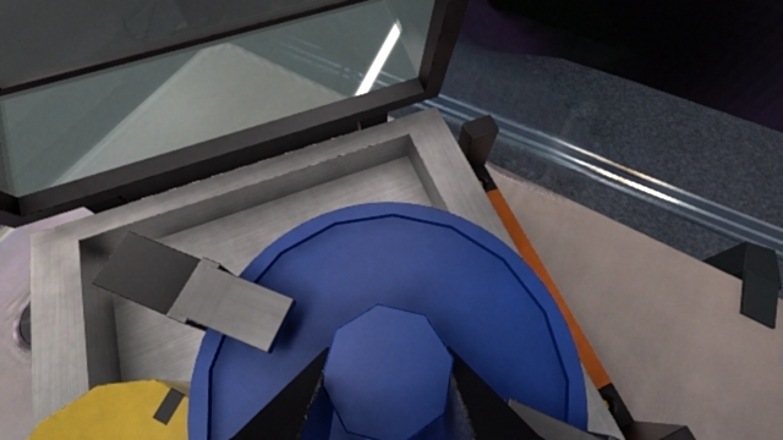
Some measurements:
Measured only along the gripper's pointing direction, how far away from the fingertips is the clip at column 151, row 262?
0.010 m
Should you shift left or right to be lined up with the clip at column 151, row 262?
left
